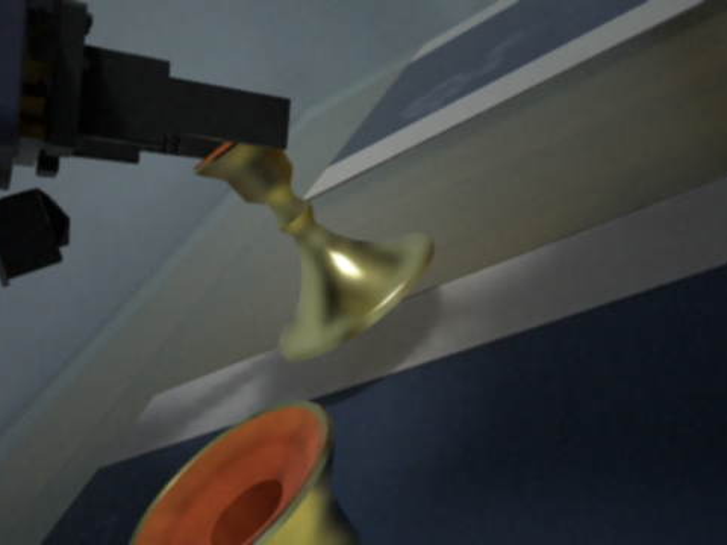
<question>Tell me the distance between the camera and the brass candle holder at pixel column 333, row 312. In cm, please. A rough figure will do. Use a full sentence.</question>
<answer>The distance from the camera to the brass candle holder at pixel column 333, row 312 is 27 cm.</answer>
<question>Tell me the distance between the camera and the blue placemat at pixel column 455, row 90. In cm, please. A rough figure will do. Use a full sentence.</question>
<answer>The distance from the camera to the blue placemat at pixel column 455, row 90 is 55 cm.</answer>
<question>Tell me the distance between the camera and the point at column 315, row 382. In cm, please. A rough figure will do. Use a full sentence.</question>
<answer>The distance from the camera to the point at column 315, row 382 is 31 cm.</answer>
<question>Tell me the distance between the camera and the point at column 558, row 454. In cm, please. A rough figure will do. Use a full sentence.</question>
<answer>The distance from the camera to the point at column 558, row 454 is 19 cm.</answer>
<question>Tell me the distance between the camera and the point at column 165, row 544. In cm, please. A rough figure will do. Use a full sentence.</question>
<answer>The distance from the camera to the point at column 165, row 544 is 12 cm.</answer>
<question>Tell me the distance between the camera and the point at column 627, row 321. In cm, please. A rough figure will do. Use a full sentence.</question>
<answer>The distance from the camera to the point at column 627, row 321 is 22 cm.</answer>
